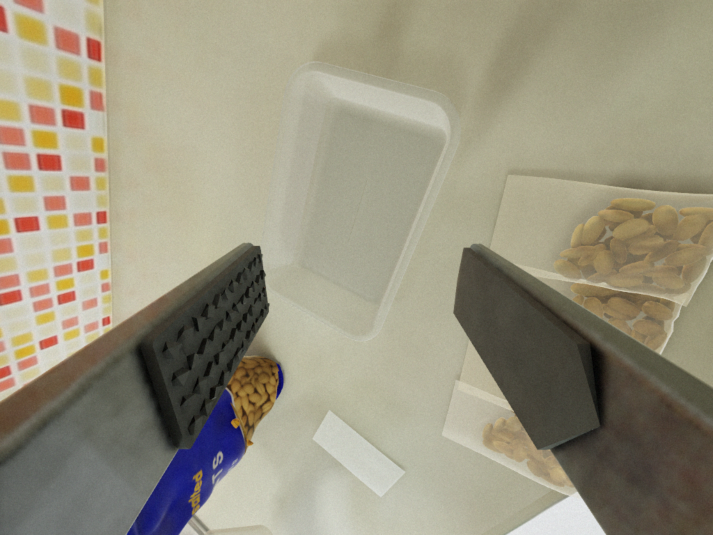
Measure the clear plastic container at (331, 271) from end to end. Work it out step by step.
True size: about 16.9 cm
Edge pixels: (319, 321), (381, 77)
Apparent size = sqrt((381 - 319)^2 + (321 - 77)^2) = 252 px
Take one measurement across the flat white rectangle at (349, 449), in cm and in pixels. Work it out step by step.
True size: about 9.7 cm
Edge pixels: (320, 425), (393, 484)
Apparent size = sqrt((393 - 320)^2 + (484 - 425)^2) = 94 px
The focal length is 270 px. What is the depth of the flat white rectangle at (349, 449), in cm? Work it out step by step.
Depth = focal length * true size / apparent size = 270 * 9.7 / 94 = 27.9 cm
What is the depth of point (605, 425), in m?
0.039
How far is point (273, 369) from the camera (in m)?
0.308
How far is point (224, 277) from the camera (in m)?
0.064
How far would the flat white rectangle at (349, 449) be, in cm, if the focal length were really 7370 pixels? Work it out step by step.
Depth = focal length * true size / apparent size = 7370 * 9.7 / 94 = 760.5 cm
